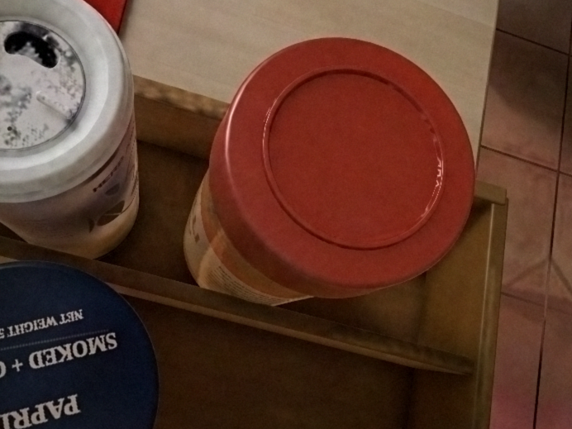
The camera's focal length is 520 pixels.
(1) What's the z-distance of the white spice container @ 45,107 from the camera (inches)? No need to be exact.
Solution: Its depth is about 4 inches.
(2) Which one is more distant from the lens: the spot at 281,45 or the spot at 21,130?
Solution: The spot at 281,45 lies farther out.
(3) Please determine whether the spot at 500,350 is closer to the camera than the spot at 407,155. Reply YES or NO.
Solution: NO.
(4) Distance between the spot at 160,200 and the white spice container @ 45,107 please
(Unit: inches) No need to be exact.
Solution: 4 inches or so.
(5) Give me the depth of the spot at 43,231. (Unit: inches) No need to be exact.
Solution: Depth: 5 inches.
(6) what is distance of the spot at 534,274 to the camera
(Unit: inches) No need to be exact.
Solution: Estimated at 52 inches.
